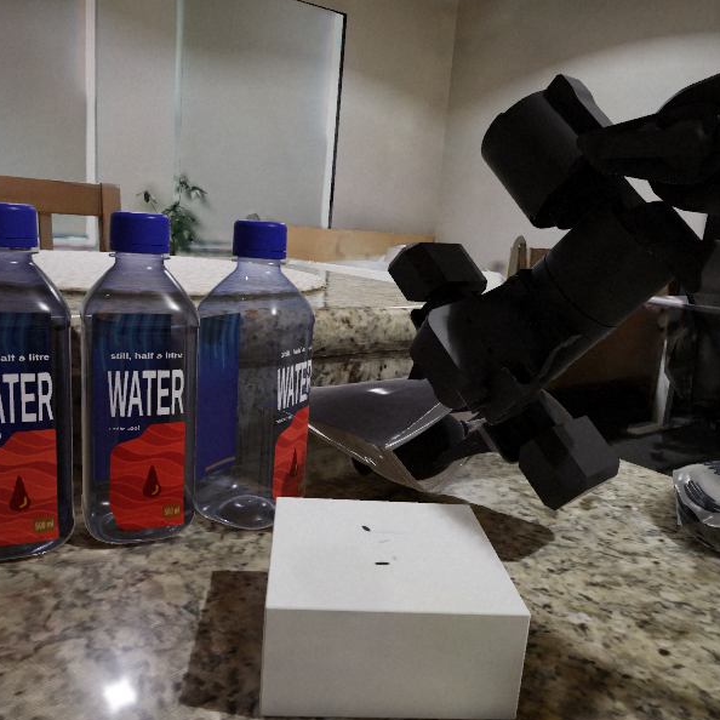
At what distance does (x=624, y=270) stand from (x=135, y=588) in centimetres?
29.2

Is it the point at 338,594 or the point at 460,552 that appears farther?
the point at 460,552

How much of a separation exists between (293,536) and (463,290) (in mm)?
210

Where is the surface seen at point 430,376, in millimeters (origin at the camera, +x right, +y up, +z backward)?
(39, -9, -373)

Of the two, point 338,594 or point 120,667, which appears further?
point 120,667

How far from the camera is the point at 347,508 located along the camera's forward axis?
335 mm

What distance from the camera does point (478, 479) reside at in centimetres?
51.9

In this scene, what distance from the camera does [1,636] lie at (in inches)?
11.46

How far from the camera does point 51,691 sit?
10.29 inches

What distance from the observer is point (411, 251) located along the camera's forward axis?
43.7 centimetres

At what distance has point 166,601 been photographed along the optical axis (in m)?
0.327

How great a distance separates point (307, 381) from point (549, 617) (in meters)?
0.186

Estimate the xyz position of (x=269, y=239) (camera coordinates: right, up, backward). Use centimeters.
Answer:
(-5.0, 6.7, -38.3)

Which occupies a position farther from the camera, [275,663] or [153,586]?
[153,586]

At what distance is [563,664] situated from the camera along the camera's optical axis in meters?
0.303

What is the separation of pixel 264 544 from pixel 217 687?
0.401 ft

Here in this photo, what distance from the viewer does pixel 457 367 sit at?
0.350 meters
